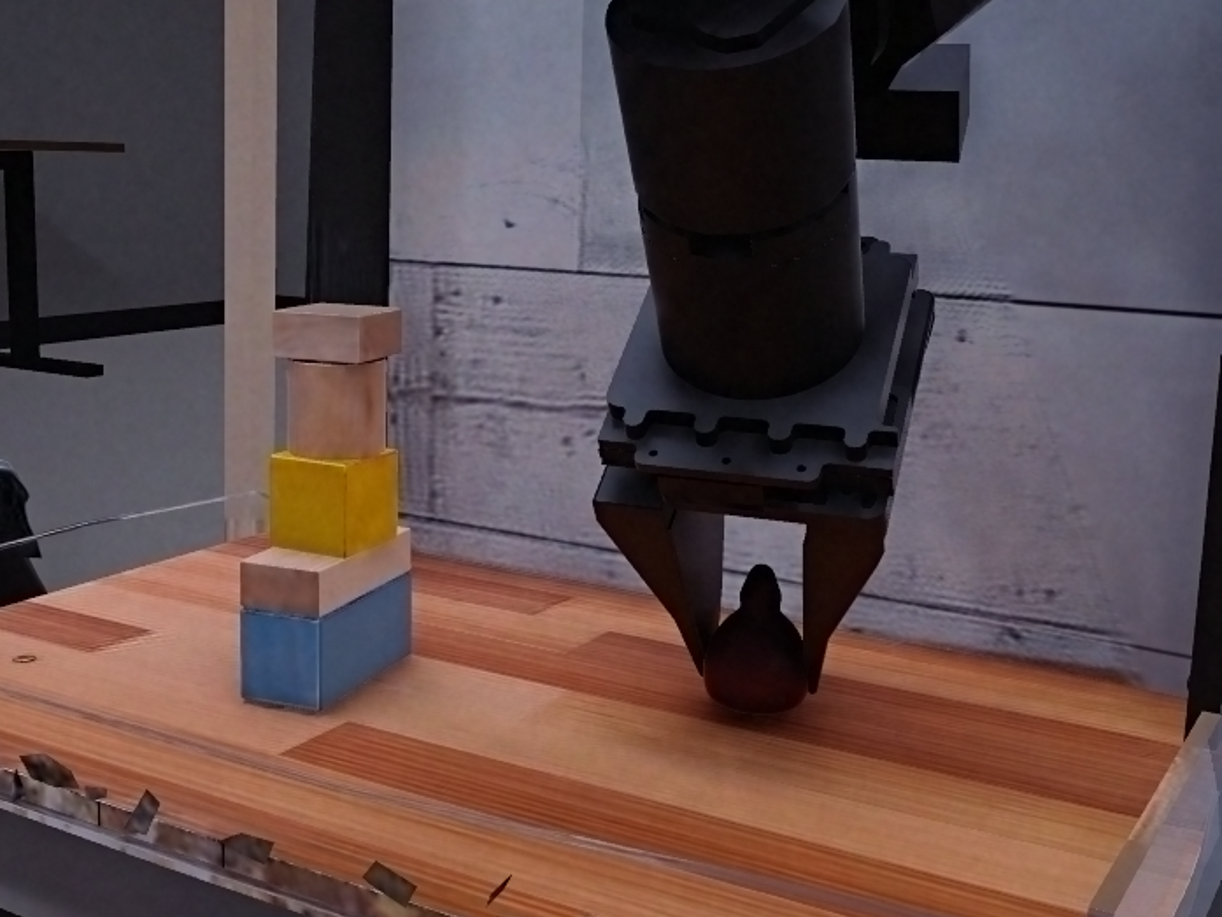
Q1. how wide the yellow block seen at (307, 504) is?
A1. 0.040 m.

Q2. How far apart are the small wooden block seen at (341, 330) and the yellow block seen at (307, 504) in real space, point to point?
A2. 0.055 m.

